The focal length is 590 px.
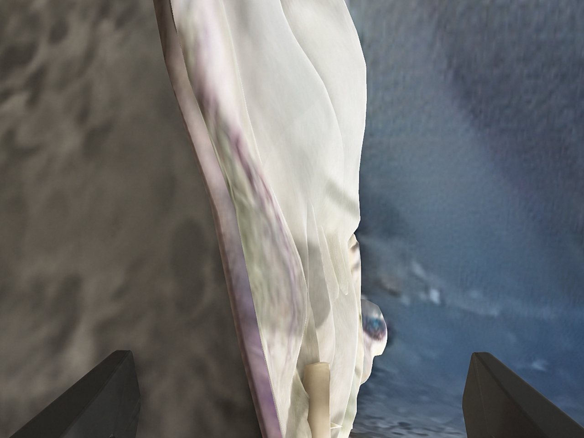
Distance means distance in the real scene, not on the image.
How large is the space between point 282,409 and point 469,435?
0.04m

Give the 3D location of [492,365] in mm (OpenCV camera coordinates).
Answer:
(34, 25, 99)

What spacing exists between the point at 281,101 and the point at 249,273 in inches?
1.17

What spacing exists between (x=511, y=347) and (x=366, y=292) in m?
0.06

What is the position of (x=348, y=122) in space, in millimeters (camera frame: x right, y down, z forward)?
(12, -20, 123)

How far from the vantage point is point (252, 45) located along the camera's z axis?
8.3 cm

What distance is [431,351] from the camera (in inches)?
8.79

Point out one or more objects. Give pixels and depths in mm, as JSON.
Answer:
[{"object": "white crumpled paper", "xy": [254, 92], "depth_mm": 84}]

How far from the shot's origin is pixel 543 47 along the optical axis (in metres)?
0.17

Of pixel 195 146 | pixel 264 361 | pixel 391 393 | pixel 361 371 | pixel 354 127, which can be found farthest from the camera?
pixel 391 393

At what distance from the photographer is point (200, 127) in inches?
2.67

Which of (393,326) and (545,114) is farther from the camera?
(393,326)

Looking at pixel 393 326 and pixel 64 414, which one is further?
pixel 393 326

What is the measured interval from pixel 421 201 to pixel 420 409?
10.6cm

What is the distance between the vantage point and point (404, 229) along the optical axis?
197 millimetres

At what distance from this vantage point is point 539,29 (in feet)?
0.55

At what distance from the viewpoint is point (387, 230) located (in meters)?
0.20

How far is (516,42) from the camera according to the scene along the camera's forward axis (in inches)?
6.70
